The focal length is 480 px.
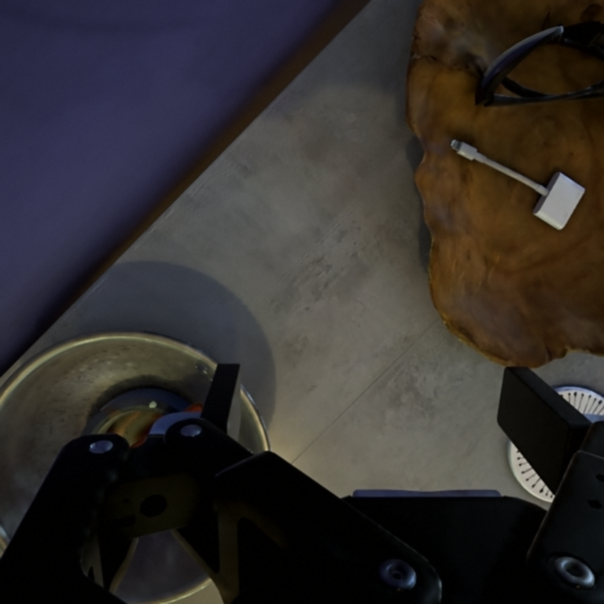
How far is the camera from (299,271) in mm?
399

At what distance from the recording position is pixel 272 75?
42.0cm

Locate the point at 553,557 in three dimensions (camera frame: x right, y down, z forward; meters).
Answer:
(0.037, 0.038, 0.072)

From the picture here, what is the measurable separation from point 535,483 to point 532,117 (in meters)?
0.308

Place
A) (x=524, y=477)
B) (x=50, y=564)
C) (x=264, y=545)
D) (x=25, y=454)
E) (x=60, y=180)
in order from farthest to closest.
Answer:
1. (x=524, y=477)
2. (x=25, y=454)
3. (x=60, y=180)
4. (x=264, y=545)
5. (x=50, y=564)

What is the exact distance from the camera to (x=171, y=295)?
0.394 meters

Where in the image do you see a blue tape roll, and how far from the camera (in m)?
[133,399], 0.373 m

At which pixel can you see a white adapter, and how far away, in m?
(554, 198), 0.383 m

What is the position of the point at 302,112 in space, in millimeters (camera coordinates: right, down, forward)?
(0, -151, 385)

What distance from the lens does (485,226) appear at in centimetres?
39.2

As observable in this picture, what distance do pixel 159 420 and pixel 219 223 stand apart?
0.286 meters

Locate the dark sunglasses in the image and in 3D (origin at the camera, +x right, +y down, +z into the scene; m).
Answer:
[591,31], at (0.199, -0.187, 0.333)

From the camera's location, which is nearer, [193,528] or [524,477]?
[193,528]

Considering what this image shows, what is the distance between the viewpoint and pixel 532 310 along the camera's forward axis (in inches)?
15.21

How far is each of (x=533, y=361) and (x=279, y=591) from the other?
345 millimetres

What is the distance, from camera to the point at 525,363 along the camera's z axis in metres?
0.367

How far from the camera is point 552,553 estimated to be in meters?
0.072

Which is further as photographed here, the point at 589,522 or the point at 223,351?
the point at 223,351

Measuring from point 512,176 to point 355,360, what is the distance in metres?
0.193

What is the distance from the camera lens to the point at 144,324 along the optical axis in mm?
396
